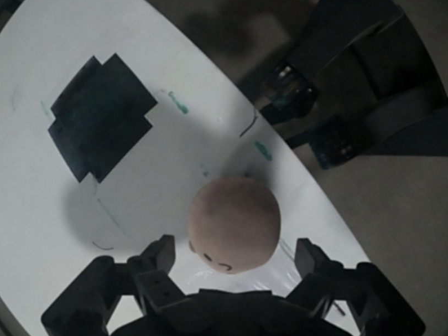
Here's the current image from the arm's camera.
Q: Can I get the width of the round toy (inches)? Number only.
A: 3.1
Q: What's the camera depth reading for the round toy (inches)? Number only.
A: 6.4
